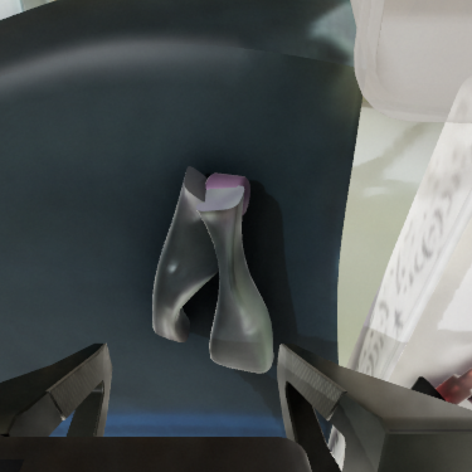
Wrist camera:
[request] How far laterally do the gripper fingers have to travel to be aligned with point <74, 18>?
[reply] Estimate: 1.5 in to the left.
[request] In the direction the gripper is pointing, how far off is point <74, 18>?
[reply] About 1.3 in along the axis.
